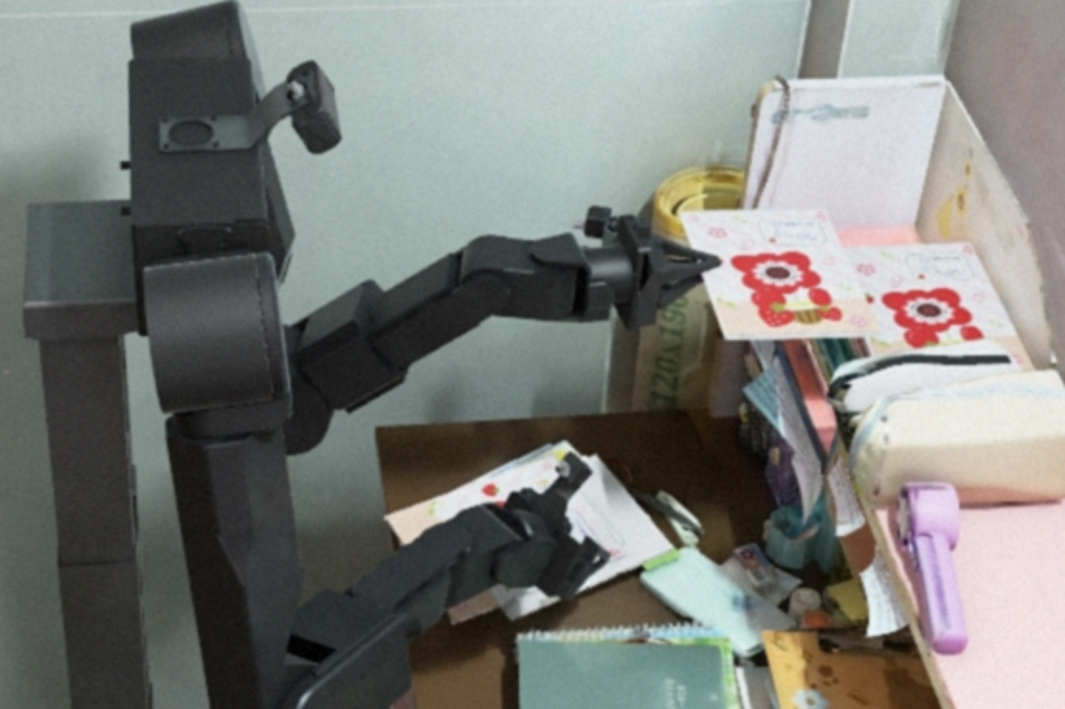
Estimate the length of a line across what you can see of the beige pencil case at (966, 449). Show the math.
Real span ≈ 11.8 cm
Opposite edges: (965, 380), (968, 501)
Span in pixels = sqrt((968 - 965)^2 + (501 - 380)^2) = 121 px
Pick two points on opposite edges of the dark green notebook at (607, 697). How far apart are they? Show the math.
Real span ≈ 20.9 cm
Opposite edges: (519, 695), (726, 700)
Span in pixels = sqrt((726 - 519)^2 + (700 - 695)^2) = 207 px
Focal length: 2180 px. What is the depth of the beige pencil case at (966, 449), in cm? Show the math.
Depth = focal length * real span / span in pixels = 2180 * 11.8 / 121 = 212.6 cm
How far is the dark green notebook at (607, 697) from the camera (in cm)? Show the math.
Depth = focal length * real span / span in pixels = 2180 * 20.9 / 207 = 220.1 cm
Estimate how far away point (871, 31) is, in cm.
236.3
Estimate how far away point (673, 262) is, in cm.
216.3
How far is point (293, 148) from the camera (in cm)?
250.2
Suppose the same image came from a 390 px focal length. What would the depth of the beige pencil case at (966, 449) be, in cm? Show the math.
Depth = focal length * real span / span in pixels = 390 * 11.8 / 121 = 38.0 cm
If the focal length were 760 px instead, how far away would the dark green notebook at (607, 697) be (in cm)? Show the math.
Depth = focal length * real span / span in pixels = 760 * 20.9 / 207 = 76.7 cm
